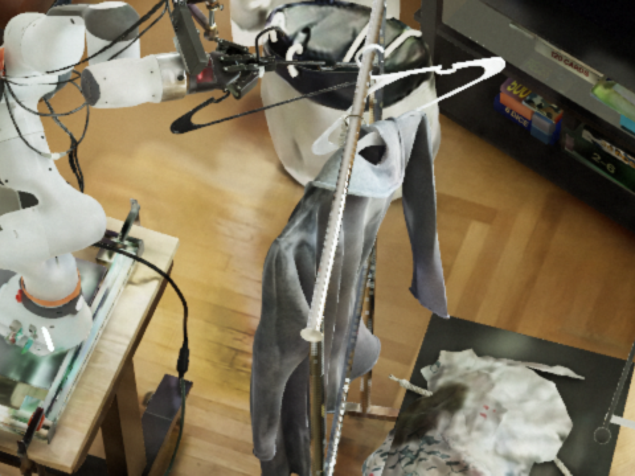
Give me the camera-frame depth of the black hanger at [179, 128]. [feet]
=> 14.8 feet.
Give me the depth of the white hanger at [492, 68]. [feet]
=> 14.8 feet.
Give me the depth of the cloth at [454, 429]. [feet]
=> 17.1 feet.
